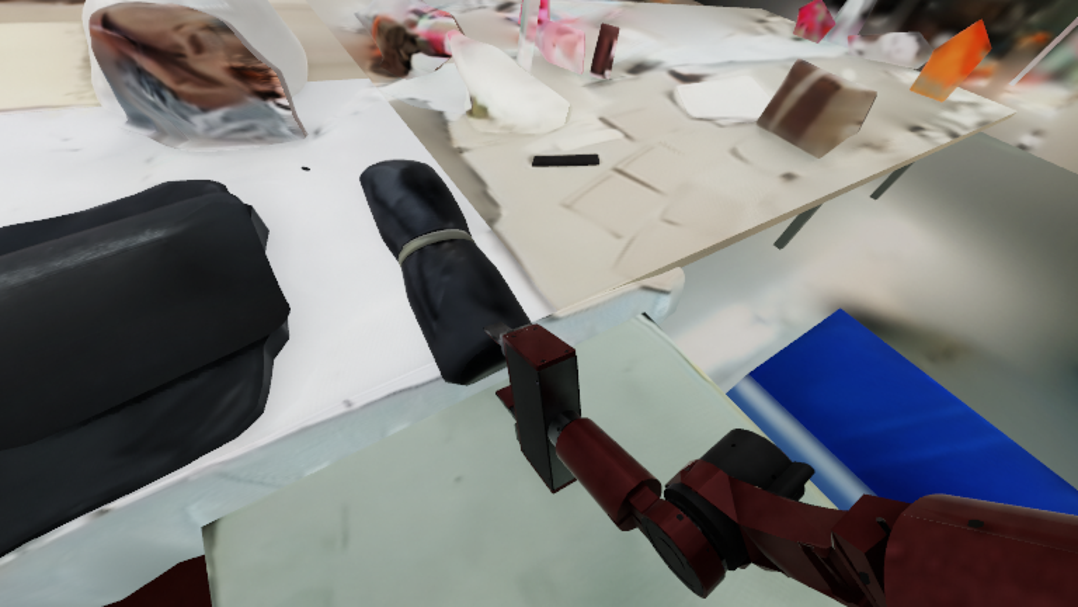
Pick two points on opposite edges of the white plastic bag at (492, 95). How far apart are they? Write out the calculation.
True size ≈ 21.4 cm
Edges: (471, 124), (518, 63)
Size in pixels = sqrt((518 - 471)^2 + (124 - 63)^2) = 77 px
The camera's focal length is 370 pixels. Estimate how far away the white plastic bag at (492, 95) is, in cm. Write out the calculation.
Distance = focal length * true size / size in pixels = 370 * 21.4 / 77 = 102.8 cm
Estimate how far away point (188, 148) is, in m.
0.735
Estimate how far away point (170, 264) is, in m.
0.501
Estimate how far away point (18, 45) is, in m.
0.882
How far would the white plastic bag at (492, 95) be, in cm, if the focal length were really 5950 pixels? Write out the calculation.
Distance = focal length * true size / size in pixels = 5950 * 21.4 / 77 = 1653.6 cm
